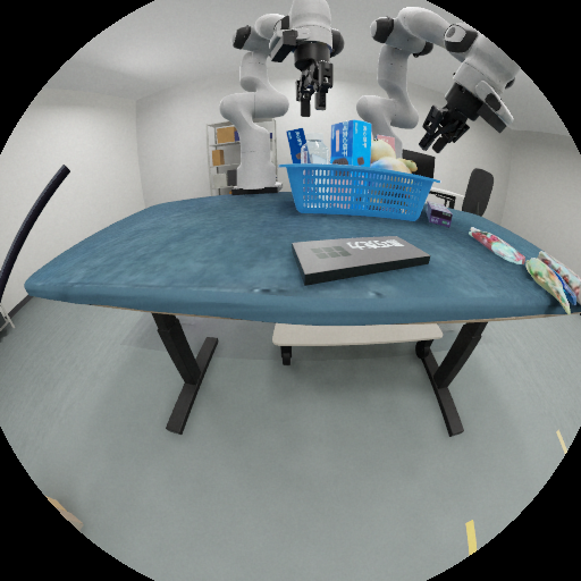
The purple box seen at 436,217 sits 16.6 in from the camera.
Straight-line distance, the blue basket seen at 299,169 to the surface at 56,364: 71.6 in.
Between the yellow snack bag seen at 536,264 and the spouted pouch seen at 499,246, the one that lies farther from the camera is the spouted pouch.
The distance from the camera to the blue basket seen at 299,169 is 14.8 in.
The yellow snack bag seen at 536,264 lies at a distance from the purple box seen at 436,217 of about 10.5 in.
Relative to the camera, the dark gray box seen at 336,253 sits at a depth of 8.9 in.
